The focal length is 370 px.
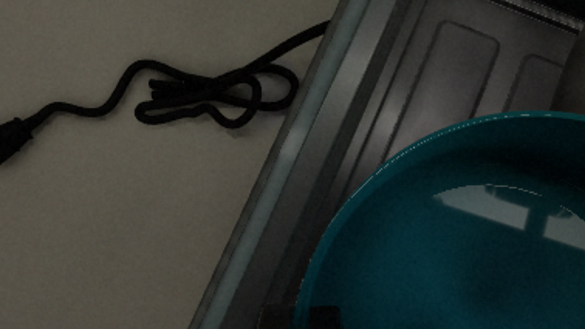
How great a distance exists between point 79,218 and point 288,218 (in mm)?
287

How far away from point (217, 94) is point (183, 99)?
0.030 metres

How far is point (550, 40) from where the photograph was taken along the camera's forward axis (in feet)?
0.464

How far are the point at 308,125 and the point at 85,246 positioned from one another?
11.29 inches

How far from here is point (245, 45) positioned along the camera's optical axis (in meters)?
0.366

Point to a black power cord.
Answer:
[0,149]

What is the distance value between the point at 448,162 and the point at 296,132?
5.2 cm

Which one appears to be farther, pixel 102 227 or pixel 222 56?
pixel 222 56

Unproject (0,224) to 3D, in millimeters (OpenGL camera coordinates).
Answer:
(-254, -56, -342)

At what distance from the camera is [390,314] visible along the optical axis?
3.90 inches

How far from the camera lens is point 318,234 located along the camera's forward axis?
0.129m

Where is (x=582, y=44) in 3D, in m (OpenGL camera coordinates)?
(0.076, 0.031, -0.094)

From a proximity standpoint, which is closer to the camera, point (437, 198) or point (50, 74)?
point (437, 198)

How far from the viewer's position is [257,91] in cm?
33.1

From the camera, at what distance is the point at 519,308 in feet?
0.318

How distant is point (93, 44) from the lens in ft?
1.235

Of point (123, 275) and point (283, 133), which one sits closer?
point (283, 133)

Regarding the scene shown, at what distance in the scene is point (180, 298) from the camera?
316 mm
